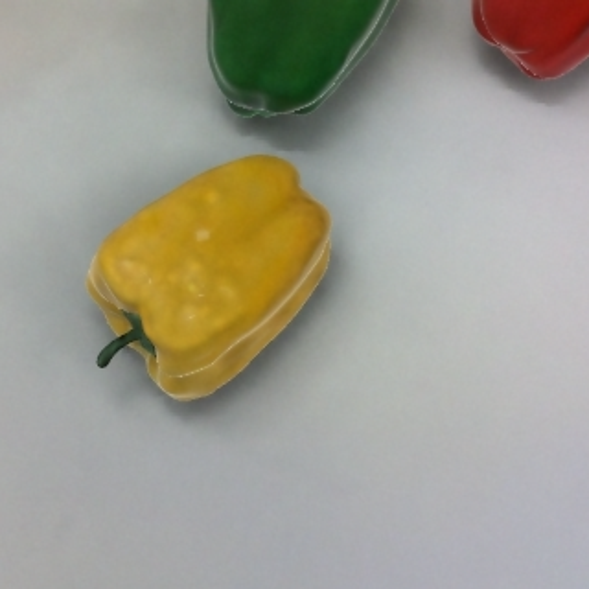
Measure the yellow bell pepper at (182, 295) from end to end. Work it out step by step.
True span ~ 10.0 cm
Opposite edges: (96, 362), (313, 197)
Apparent span = sqrt((313 - 96)**2 + (362 - 197)**2) = 273 px
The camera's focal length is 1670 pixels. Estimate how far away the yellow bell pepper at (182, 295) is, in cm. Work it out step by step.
Distance = focal length * true span / apparent span = 1670 * 10.0 / 273 = 61.2 cm
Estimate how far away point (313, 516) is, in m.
0.636
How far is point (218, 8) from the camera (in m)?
0.618
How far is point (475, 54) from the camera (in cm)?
65.2
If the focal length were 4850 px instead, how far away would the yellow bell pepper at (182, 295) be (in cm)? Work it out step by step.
Distance = focal length * true span / apparent span = 4850 * 10.0 / 273 = 177.7 cm
